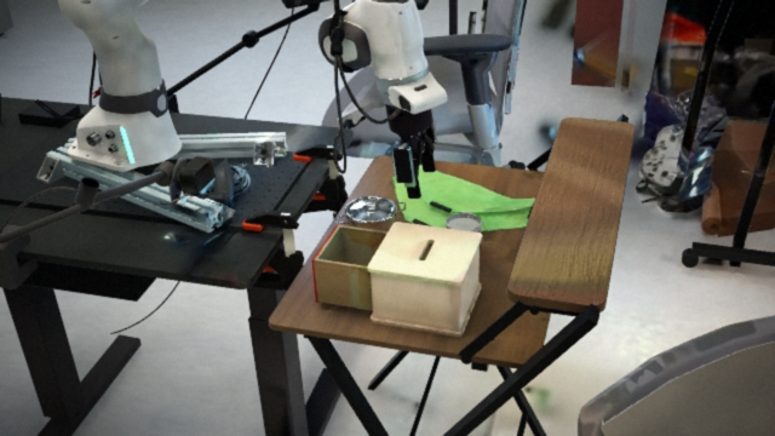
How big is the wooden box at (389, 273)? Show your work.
Physical span ≈ 29.1 cm
Edges: (312, 263), (481, 286)
Span in pixels = sqrt((481 - 312)^2 + (286 - 263)^2) = 171 px
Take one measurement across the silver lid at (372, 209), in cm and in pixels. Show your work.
Physical span ≈ 9.9 cm
Edges: (345, 209), (396, 209)
Span in pixels = 396 - 345 = 51 px
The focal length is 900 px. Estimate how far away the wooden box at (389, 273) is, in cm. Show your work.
Distance = focal length * physical span / span in pixels = 900 * 29.1 / 171 = 153.2 cm
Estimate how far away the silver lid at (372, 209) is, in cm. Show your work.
Distance = focal length * physical span / span in pixels = 900 * 9.9 / 51 = 174.7 cm
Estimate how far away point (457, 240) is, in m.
1.48
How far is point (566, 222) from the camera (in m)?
1.47
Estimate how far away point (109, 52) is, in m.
1.62
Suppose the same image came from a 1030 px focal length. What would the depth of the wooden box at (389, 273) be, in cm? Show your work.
Distance = focal length * physical span / span in pixels = 1030 * 29.1 / 171 = 175.3 cm
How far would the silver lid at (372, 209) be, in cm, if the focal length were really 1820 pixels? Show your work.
Distance = focal length * physical span / span in pixels = 1820 * 9.9 / 51 = 353.3 cm
